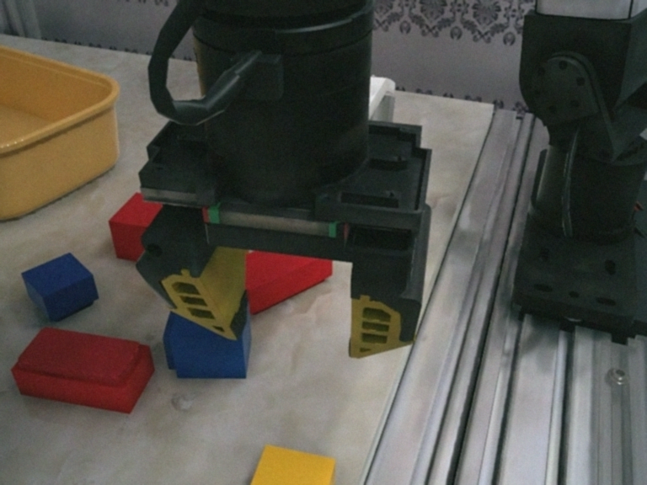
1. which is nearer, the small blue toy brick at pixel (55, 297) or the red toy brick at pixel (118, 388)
The red toy brick
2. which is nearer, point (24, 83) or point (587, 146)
Point (587, 146)
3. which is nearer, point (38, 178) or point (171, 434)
Point (171, 434)
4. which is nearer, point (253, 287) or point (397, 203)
Point (397, 203)
